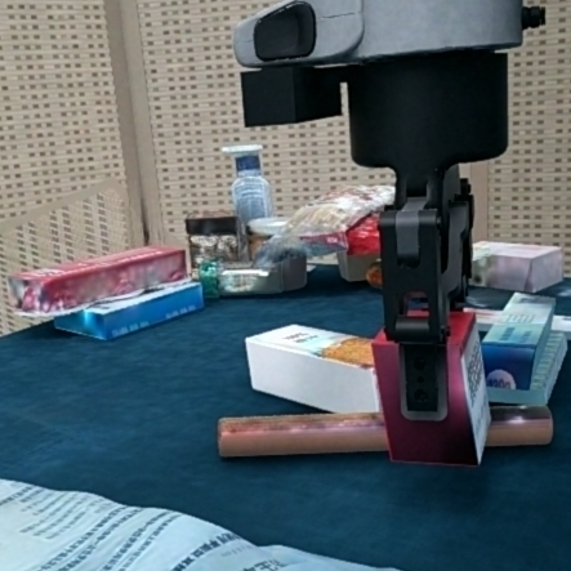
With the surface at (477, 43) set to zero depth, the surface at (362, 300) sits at 56 centimetres.
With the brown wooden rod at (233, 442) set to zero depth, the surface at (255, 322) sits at 34 centimetres.
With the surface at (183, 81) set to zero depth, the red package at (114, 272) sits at -80 centimetres.
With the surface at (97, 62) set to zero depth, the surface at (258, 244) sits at -64 centimetres.
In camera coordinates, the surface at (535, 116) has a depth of 161 centimetres.
